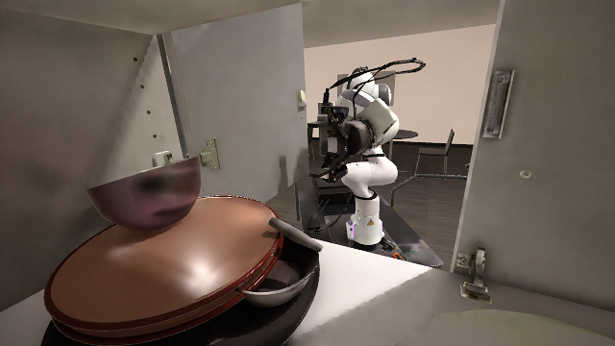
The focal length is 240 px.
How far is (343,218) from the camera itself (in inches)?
56.86

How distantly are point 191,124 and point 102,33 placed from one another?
0.144 meters

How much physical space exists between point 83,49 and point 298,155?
49.2cm

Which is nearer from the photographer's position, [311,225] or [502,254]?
[502,254]

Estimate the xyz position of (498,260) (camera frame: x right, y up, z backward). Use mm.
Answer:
(180, -83, -226)

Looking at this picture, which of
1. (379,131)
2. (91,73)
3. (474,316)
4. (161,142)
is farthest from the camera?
(379,131)

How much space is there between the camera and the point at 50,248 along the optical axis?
246mm

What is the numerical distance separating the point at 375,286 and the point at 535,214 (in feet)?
0.491

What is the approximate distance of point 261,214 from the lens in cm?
27.6

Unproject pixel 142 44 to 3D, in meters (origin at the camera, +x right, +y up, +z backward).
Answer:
(-0.209, 0.162, -0.303)

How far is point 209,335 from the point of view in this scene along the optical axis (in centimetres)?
18.6

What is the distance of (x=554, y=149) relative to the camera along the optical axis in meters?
0.183

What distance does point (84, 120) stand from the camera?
0.850 ft

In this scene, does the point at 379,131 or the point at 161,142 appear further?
the point at 379,131

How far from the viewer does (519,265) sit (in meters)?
0.219

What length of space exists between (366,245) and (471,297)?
1.015 m

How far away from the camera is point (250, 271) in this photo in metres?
0.188
